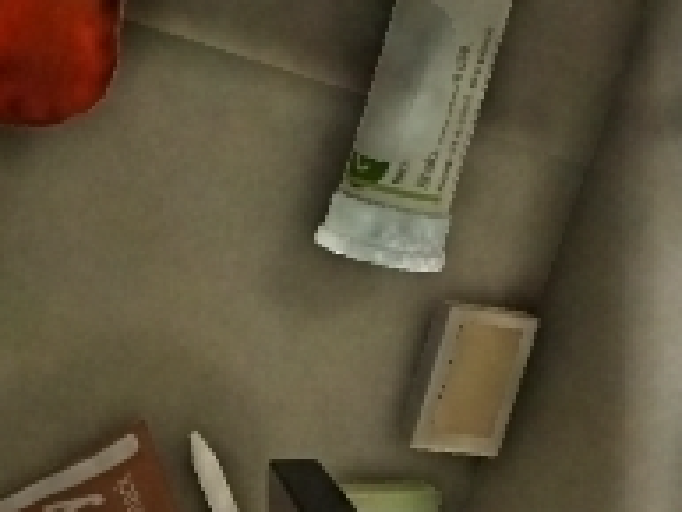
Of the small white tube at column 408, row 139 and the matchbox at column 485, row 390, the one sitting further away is the matchbox.
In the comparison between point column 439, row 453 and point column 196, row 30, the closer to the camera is point column 196, row 30.
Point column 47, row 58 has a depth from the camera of 29.3 cm.
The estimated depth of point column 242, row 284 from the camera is 36.3 cm.
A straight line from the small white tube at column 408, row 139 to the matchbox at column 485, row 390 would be 9.4 cm long.
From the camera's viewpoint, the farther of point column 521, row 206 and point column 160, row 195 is point column 521, row 206.
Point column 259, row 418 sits 37.8 cm from the camera.
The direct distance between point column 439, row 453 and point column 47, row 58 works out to 18.5 cm.
